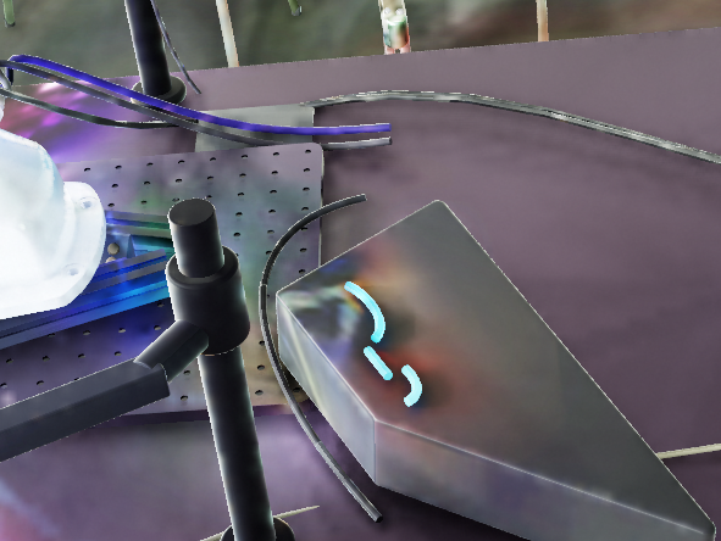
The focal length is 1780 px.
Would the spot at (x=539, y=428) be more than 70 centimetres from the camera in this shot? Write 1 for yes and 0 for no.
1
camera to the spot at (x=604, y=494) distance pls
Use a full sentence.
By my estimate, the spot at (x=604, y=494) is 102.4 centimetres from the camera.
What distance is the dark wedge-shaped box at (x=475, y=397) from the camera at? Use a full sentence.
The z-distance from the camera to the dark wedge-shaped box at (x=475, y=397) is 109.4 centimetres.
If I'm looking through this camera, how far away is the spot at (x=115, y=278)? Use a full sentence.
Relative to the camera, the spot at (x=115, y=278) sits at a depth of 126.7 centimetres.
